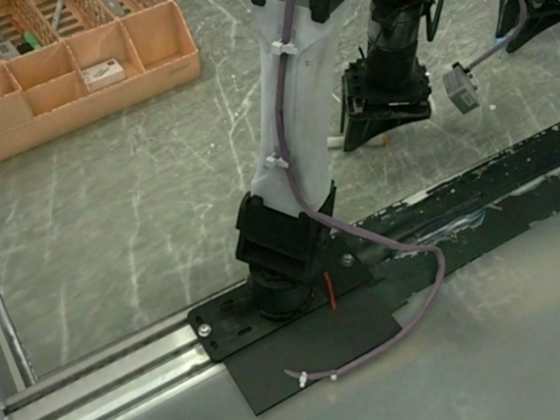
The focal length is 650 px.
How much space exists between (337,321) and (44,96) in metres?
0.498

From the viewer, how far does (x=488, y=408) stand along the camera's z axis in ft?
2.055

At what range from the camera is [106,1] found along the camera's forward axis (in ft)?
3.491

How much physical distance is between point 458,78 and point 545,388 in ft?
1.206

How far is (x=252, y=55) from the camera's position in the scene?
100.4 cm

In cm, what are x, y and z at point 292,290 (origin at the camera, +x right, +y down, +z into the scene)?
(1.3, 8.1, 64.8)

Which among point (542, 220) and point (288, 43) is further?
point (542, 220)

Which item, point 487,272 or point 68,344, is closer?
point 68,344

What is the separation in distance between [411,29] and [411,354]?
0.348 meters

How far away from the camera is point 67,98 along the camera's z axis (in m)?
0.907

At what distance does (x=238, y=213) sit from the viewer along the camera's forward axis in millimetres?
640

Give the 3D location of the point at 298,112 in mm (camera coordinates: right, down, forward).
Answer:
(15, -76, 522)

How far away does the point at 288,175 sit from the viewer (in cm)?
55.4

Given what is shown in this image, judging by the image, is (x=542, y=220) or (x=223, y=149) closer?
(x=542, y=220)

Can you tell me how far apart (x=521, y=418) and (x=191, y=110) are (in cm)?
58.3

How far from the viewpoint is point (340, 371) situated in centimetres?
64.4

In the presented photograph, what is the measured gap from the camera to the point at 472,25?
1.042m

